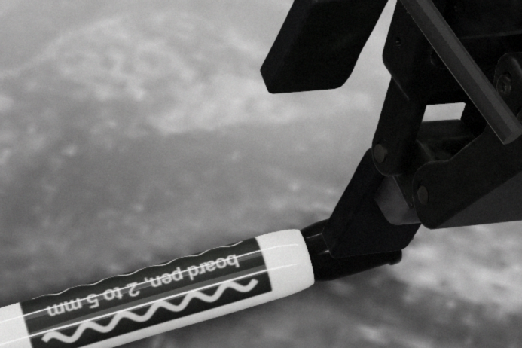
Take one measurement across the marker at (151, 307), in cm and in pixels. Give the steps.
Physical size ≈ 1.7 cm
Endpoints: (140, 269), (159, 333)
Apparent size = √((159 − 140)² + (333 − 269)²) = 67 px
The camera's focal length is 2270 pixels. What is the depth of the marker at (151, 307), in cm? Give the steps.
Distance from the camera = focal length × physical size ÷ apparent size = 2270 × 1.7 ÷ 67 = 57.6 cm
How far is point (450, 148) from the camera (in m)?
0.513
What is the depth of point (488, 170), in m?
0.474
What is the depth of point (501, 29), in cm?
47.3
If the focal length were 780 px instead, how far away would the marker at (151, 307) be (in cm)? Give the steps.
Distance from the camera = focal length × physical size ÷ apparent size = 780 × 1.7 ÷ 67 = 19.8 cm
